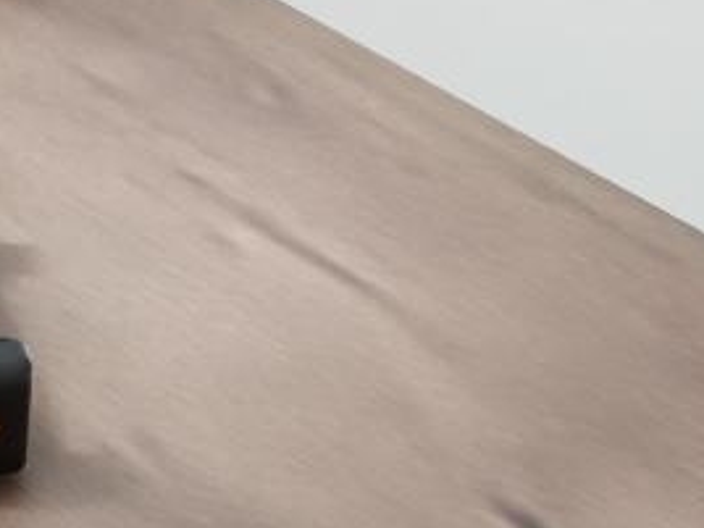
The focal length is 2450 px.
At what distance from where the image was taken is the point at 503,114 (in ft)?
3.510

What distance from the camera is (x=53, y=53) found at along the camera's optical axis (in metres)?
0.649

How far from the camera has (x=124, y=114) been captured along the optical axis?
0.634 meters

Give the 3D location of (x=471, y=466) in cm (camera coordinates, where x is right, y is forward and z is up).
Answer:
(2.7, 55.7, -4.6)

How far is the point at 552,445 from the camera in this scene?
1.856 feet

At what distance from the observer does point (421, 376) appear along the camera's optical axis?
577mm

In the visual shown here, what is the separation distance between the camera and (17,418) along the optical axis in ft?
1.708

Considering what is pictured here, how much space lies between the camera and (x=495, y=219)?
0.623 metres

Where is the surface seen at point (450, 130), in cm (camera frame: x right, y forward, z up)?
(2.6, 64.7, 3.5)

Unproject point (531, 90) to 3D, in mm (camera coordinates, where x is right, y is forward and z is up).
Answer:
(77, 1053, 74)

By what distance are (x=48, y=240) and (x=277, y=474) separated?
9.1cm

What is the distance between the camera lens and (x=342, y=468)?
21.70 inches

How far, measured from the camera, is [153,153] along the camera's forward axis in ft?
2.046

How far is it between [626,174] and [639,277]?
43.5 centimetres
